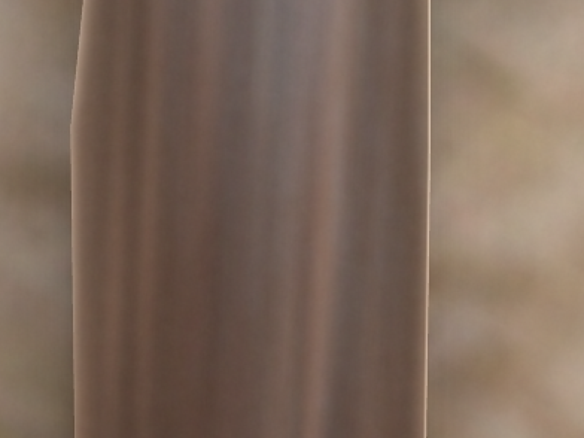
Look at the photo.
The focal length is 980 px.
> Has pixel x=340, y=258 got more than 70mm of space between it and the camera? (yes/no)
Yes
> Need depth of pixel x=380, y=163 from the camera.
93mm
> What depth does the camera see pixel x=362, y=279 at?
93mm
